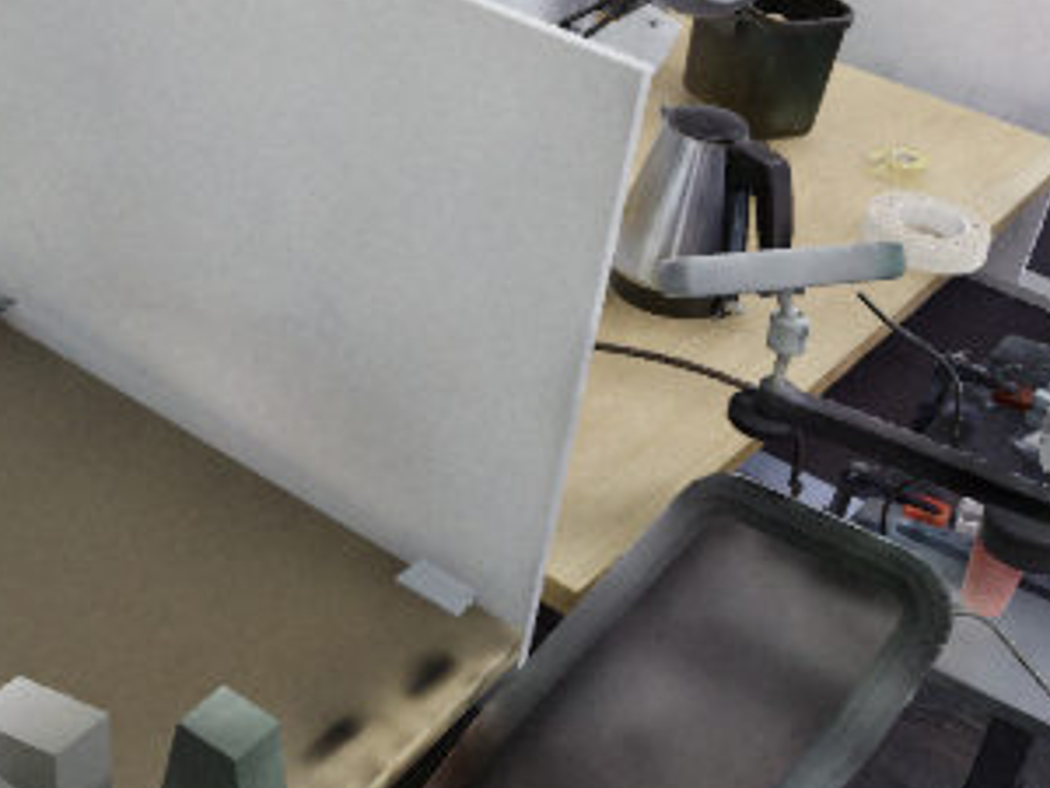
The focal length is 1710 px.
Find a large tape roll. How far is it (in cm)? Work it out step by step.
Position in the image: (957, 222)
Edges: (863, 217), (986, 248)
Size in pixels = sqrt((986 - 863)^2 + (248 - 217)^2) = 127 px
True size ≈ 13.0 cm
Depth = focal length * true size / size in pixels = 1710 * 13.0 / 127 = 175.0 cm
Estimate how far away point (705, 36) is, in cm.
208.1
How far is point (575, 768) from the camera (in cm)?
111.2
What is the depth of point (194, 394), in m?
1.487
